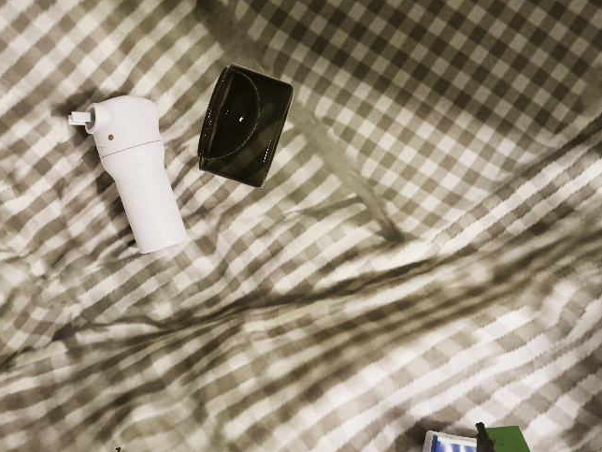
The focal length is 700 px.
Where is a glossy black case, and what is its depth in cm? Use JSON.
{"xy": [248, 149], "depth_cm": 47.1}
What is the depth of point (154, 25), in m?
0.502
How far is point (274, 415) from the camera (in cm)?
40.8
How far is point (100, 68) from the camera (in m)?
0.494
